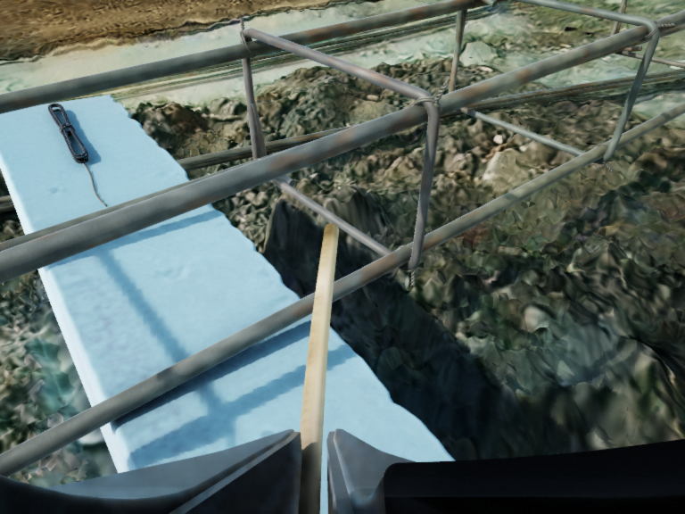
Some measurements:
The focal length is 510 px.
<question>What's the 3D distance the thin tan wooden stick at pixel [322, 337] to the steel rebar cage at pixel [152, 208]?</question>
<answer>approx 69 millimetres</answer>
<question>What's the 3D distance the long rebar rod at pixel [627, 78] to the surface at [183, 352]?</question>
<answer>approx 1081 millimetres</answer>
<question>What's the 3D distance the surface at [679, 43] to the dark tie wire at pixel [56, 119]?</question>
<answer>approx 1529 millimetres</answer>
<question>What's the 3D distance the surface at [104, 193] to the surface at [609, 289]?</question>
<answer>approx 462 millimetres</answer>
